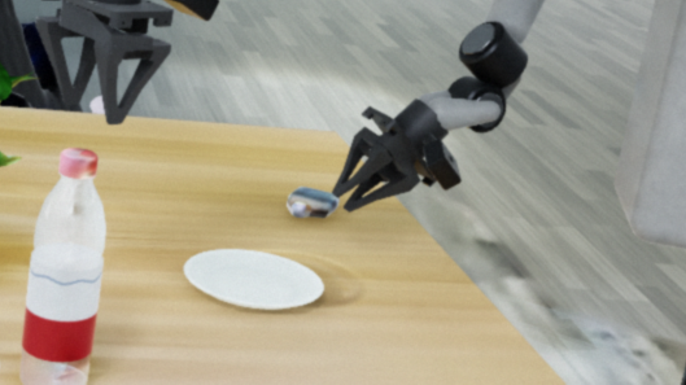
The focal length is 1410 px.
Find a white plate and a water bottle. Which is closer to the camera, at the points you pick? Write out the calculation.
White plate: at (223, 266), depth ≈ 157.7 cm
Water bottle: at (68, 257), depth ≈ 119.2 cm
Comparison: 119.2 < 157.7
Closer: water bottle
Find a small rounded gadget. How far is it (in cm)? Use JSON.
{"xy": [301, 201], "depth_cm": 178.5}
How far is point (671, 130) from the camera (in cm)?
134.1
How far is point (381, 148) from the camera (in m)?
1.58
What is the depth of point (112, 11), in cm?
112.0
